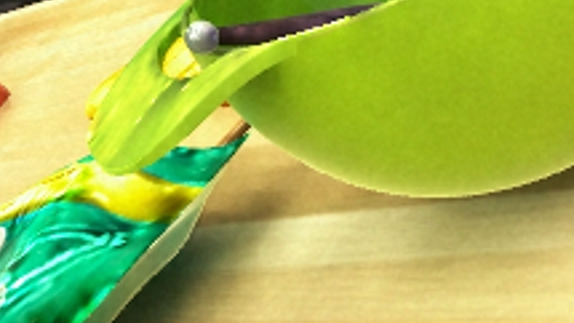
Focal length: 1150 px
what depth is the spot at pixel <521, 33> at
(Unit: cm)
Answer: The depth is 27.0 centimeters.
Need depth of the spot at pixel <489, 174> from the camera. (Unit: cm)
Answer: I'd estimate 30.9 centimeters.
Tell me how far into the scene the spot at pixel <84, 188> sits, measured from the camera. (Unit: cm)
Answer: Around 42.3 centimeters.
